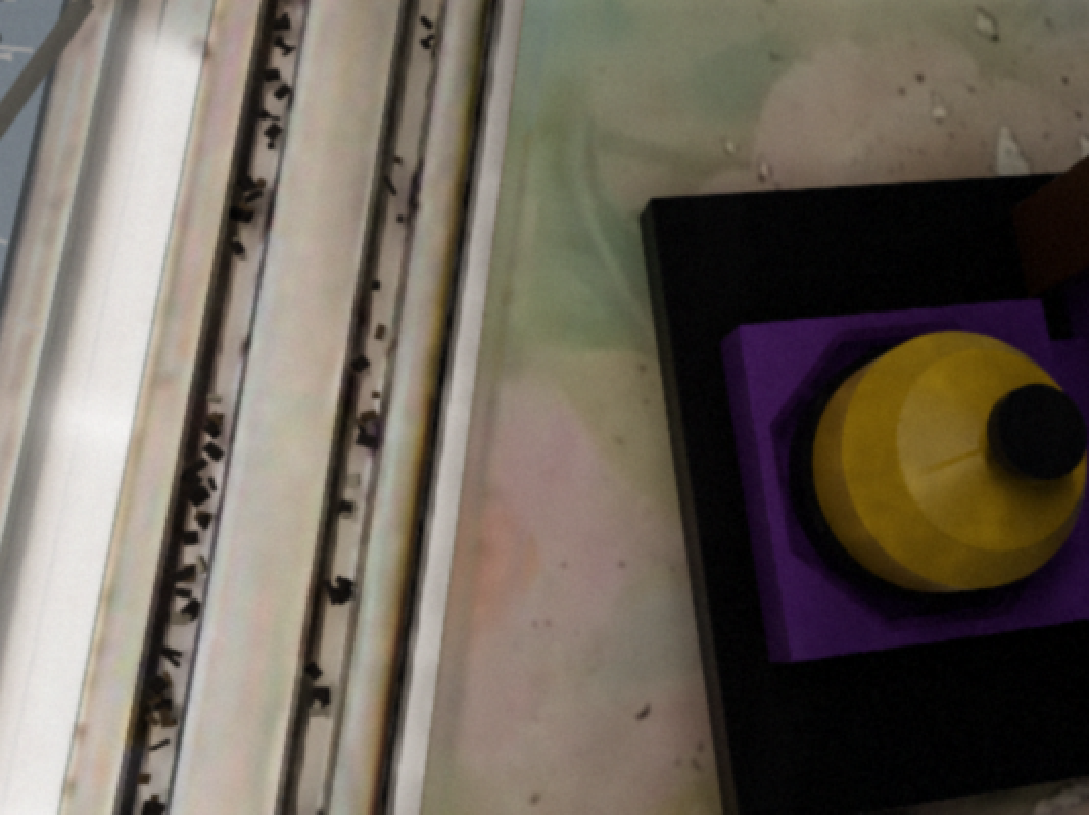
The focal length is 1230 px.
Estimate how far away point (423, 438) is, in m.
0.259
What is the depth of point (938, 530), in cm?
21.2
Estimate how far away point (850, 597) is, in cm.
23.6
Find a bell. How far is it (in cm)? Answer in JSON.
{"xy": [883, 440], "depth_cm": 21.6}
